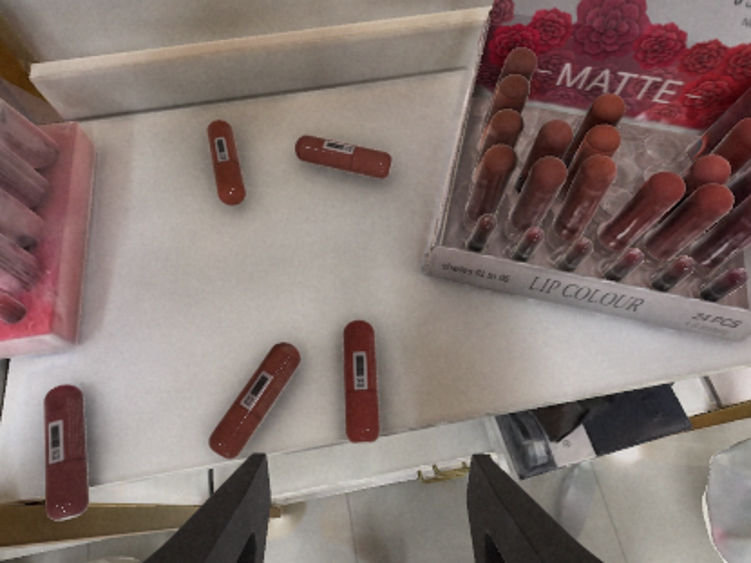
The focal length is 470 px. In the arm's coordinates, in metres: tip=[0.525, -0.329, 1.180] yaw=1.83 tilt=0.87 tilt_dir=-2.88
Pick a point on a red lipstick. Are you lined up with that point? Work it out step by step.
Red lipstick: pixel (616, 229)
Spot straight below the gripper: (365, 503)
Offset right in the image: about 0.170 m
Offset up in the image: about 0.165 m
Image right, in the arm's axes = (cos(yaw), sin(yaw)) = (cos(1.83), sin(1.83)) = (-0.256, 0.967)
Image up, in the arm's axes = (-sin(yaw), cos(yaw)) = (-0.967, -0.256)
Move = offset right * image right + offset up * image up = 0.170 * (-0.256, 0.967) + 0.165 * (-0.967, -0.256) = (-0.203, 0.122) m
Target = tip + move = (0.525, -0.329) + (-0.203, 0.122) = (0.322, -0.207) m
Distance to move = sqrt((-0.203)^2 + 0.122^2) = 0.237 m
Lined up (within 0.02 m)? 0.237 >= 0.02, so no
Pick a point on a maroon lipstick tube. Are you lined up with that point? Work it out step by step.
Maroon lipstick tube: pixel (67, 477)
Spot straight below the gripper: (365, 503)
Offset right in the image: about -0.171 m
Offset up in the image: about 0.009 m
Image right, in the arm's axes = (cos(yaw), sin(yaw)) = (cos(1.83), sin(1.83)) = (-0.256, 0.967)
Image up, in the arm's axes = (-sin(yaw), cos(yaw)) = (-0.967, -0.256)
Move = offset right * image right + offset up * image up = -0.171 * (-0.256, 0.967) + 0.009 * (-0.967, -0.256) = (0.035, -0.168) m
Target = tip + move = (0.525, -0.329) + (0.035, -0.168) = (0.560, -0.497) m
Distance to move = sqrt(0.035^2 + (-0.168)^2) = 0.172 m
Lined up (within 0.02 m)? 0.172 >= 0.02, so no
